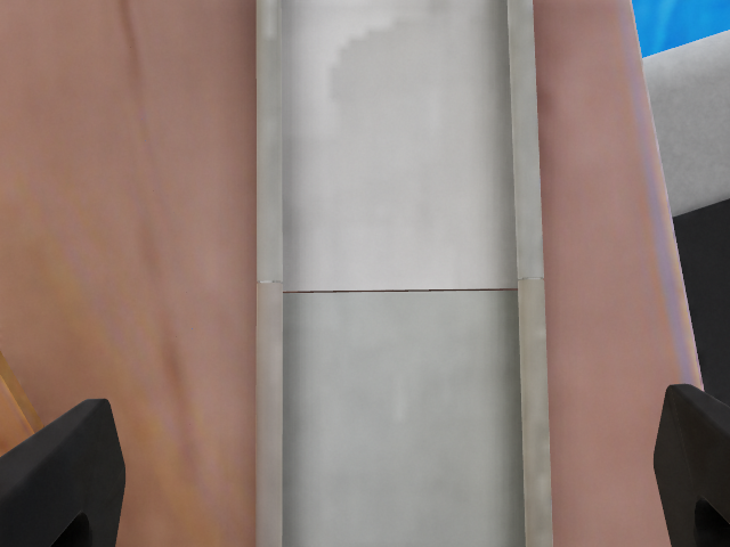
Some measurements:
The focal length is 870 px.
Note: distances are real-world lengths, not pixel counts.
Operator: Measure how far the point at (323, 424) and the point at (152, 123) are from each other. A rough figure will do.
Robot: 8 centimeters
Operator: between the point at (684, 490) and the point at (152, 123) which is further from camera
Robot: The point at (152, 123)
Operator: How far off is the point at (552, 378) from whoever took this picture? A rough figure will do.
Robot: 19 centimeters
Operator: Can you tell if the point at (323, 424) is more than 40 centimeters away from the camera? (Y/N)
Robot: N
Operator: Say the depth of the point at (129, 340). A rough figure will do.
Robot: 19 centimeters
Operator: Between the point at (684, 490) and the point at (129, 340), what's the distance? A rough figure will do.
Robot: 12 centimeters
